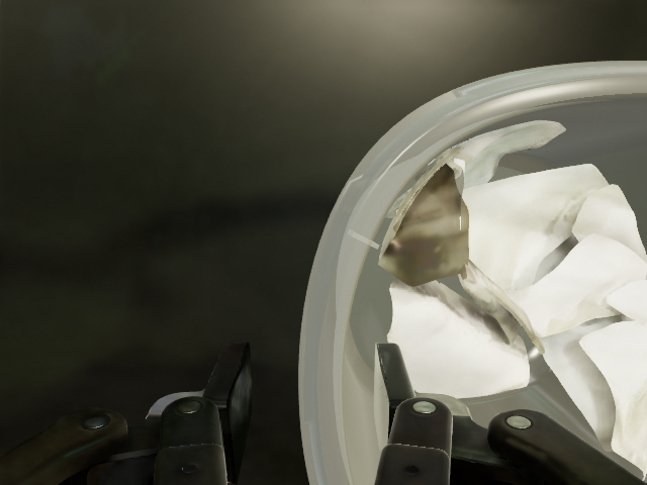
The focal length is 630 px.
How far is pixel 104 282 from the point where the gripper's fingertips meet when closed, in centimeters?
8.0

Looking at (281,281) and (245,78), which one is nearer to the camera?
(245,78)

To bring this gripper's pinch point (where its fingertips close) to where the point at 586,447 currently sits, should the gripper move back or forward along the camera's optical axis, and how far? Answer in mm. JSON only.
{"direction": "back", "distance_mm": 62}

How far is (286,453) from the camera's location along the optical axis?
9.78 inches

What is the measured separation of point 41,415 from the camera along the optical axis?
216 mm

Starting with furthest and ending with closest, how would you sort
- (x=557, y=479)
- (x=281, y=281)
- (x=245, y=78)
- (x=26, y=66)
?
(x=281, y=281) > (x=245, y=78) > (x=26, y=66) > (x=557, y=479)

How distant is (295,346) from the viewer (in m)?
0.24

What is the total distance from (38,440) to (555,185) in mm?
183

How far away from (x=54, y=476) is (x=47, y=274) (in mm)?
106

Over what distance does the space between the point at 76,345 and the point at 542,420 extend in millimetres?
154

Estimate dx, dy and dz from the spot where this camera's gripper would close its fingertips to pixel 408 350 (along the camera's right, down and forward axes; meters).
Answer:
(0.034, 0.000, 0.040)

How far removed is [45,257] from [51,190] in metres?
0.02

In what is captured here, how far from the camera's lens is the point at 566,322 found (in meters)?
0.22

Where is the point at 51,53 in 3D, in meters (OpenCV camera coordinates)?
(-0.083, -0.058, 0.192)

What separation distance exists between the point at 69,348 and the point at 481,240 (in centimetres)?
14.7

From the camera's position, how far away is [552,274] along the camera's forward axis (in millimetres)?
218

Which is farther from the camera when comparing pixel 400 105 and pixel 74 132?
pixel 400 105

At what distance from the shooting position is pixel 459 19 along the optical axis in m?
0.23

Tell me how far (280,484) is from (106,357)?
0.09 m

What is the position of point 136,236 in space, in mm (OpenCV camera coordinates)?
(-63, -2, 212)

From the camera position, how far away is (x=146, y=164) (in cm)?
20.8

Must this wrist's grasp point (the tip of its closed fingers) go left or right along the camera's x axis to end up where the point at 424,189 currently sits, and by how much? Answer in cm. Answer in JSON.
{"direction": "right", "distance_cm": 3.0}

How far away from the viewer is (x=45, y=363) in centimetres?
21.2

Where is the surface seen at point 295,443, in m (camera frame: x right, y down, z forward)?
(-0.011, 0.079, 0.249)

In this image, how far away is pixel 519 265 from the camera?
0.23m

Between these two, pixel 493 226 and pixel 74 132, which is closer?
pixel 74 132

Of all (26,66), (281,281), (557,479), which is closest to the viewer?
(557,479)
